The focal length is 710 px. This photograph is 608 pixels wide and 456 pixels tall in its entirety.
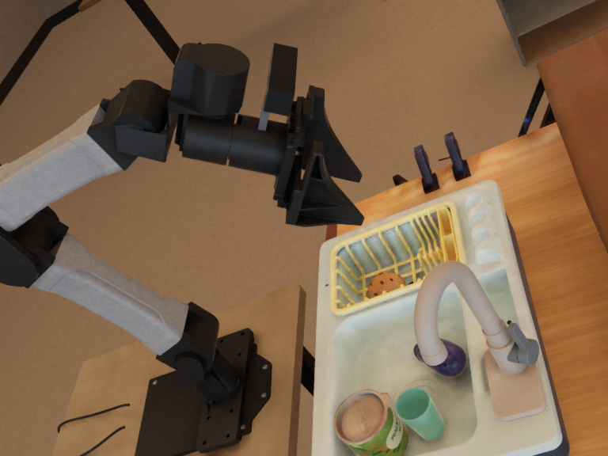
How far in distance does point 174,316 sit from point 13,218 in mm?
248

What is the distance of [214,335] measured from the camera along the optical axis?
3.214ft

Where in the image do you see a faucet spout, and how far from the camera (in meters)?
[509,356], 0.682 meters

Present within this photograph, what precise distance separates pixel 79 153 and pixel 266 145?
0.196 m

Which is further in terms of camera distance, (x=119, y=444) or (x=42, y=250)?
(x=119, y=444)

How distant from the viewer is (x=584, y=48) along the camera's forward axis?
990 millimetres

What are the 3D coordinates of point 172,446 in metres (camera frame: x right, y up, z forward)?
(-0.192, -0.319, 1.029)

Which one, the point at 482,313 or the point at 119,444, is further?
the point at 119,444

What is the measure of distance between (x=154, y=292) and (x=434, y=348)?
1.541 feet

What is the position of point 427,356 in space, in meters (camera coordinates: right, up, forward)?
(0.104, -0.108, 0.596)

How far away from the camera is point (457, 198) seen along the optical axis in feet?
3.059

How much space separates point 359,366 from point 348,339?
0.126 ft

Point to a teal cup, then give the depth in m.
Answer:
[431, 420], 0.748 m

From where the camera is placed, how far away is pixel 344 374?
0.858 m

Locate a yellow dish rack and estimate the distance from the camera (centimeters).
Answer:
(449,232), 94.5 centimeters

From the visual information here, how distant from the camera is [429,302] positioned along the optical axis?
1.919ft

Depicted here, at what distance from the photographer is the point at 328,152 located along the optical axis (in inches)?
31.75

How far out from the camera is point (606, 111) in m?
0.881

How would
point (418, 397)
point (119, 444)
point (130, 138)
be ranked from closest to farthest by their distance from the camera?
point (130, 138), point (418, 397), point (119, 444)

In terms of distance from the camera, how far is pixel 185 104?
0.697 meters
